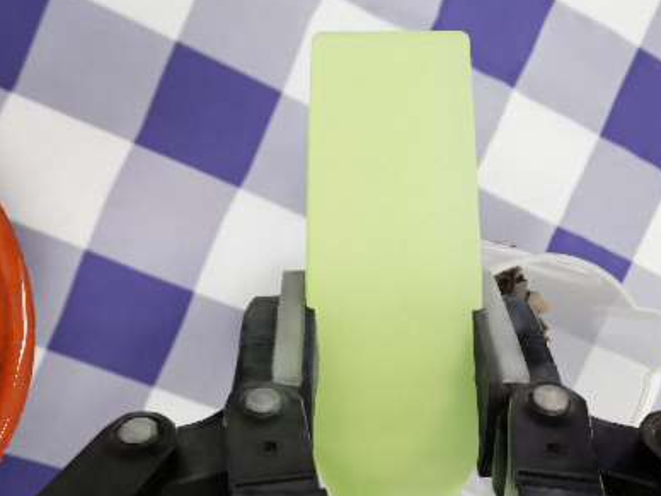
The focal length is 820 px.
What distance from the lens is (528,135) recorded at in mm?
336

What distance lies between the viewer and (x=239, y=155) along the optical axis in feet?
1.00

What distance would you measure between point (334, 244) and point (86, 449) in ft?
0.19

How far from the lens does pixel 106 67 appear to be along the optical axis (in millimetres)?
285

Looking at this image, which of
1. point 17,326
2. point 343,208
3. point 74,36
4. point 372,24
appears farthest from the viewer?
point 372,24

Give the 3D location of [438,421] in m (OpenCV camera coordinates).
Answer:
(0.019, 0.031, 0.146)

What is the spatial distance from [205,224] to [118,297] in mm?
41

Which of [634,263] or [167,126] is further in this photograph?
[634,263]

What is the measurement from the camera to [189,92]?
0.29 meters

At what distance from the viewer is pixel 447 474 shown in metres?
0.15

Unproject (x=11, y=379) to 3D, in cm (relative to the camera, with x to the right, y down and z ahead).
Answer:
(-9.3, 3.8, 24.0)

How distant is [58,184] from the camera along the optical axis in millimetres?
288

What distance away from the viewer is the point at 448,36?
0.16 metres

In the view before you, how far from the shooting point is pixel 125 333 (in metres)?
0.30

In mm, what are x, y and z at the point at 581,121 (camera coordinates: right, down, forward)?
(104, -52, 341)

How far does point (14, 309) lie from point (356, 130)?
5.10 inches

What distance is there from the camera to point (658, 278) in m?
0.37

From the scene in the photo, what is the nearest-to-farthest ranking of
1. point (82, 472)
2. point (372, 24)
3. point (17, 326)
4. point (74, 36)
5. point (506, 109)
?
point (82, 472) → point (17, 326) → point (74, 36) → point (372, 24) → point (506, 109)

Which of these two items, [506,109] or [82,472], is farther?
[506,109]

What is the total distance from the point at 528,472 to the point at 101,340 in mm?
219

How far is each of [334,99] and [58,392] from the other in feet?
0.63

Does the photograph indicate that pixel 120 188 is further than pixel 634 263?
No

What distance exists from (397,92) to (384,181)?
1.9 centimetres
